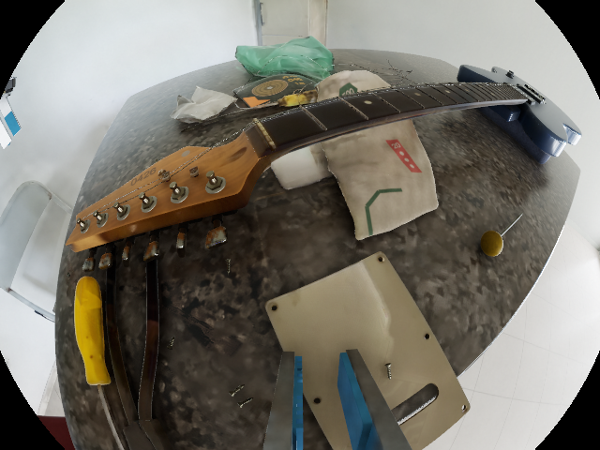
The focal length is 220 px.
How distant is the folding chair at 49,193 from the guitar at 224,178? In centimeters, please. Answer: 86.9 centimetres
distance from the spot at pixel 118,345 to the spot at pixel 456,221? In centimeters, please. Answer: 29.4 centimetres
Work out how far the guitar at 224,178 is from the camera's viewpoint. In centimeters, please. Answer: 13.3 centimetres
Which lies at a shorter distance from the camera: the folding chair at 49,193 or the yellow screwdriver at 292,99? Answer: the yellow screwdriver
